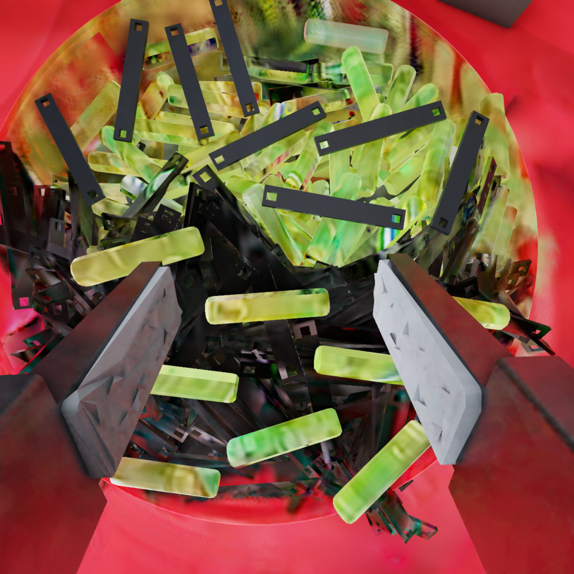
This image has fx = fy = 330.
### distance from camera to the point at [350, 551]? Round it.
16 cm

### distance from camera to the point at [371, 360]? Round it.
10 cm

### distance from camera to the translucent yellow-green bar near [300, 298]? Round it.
10 cm

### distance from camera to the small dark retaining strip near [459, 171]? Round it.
12 cm

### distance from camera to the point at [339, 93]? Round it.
16 cm

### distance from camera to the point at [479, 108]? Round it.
15 cm

